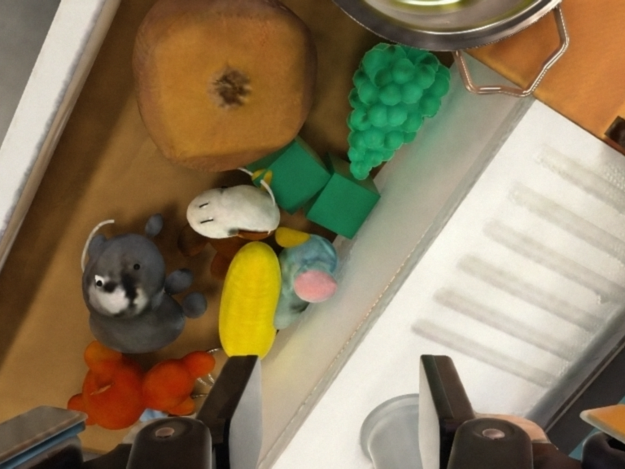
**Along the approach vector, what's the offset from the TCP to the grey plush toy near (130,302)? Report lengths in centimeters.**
15.6 centimeters ahead.

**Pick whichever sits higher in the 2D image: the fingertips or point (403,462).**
In the 2D image, the fingertips appear higher than point (403,462).

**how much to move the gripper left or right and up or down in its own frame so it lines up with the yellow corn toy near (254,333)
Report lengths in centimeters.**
To line the gripper up with the yellow corn toy near (254,333) in its own frame, it should move 5.3 centimeters left and 5.1 centimeters down.

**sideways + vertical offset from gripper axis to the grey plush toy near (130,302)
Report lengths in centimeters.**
It's 10.3 centimeters left and 2.2 centimeters down in the gripper's frame.

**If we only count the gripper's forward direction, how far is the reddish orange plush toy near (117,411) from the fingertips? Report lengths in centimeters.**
18.7 centimeters forward.

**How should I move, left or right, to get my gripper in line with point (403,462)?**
The answer is right.

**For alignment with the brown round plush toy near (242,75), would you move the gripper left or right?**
Hmm, left.

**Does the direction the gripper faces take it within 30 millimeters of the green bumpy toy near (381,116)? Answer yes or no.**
No.

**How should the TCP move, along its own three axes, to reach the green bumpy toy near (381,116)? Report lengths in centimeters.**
The hand-frame displacement from the fingertips to the green bumpy toy near (381,116) is 1.5 centimeters right, 6.5 centimeters up and 17.3 centimeters forward.

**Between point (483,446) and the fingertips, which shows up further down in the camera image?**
In the camera image, point (483,446) appears further down.

